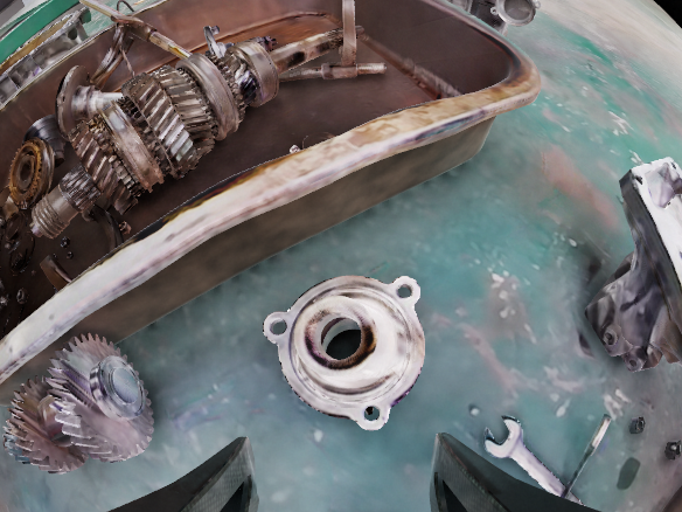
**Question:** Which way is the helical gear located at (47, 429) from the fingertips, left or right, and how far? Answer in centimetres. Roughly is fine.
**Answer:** Probably 20 cm left.

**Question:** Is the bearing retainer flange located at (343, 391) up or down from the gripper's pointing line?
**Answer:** Go down.

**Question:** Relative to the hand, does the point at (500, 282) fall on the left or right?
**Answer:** right

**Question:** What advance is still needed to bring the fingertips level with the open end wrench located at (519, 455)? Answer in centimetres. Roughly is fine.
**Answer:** I'd say 7 cm.

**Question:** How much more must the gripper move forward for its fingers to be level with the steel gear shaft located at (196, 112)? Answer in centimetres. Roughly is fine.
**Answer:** Roughly 17 cm.

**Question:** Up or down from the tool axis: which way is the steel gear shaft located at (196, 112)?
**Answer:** It's up.

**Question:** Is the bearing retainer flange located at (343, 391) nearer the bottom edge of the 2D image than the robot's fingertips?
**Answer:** No.

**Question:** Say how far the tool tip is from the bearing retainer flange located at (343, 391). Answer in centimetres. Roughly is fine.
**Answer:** My estimate: 7 cm.

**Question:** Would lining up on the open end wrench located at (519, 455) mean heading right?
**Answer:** Yes

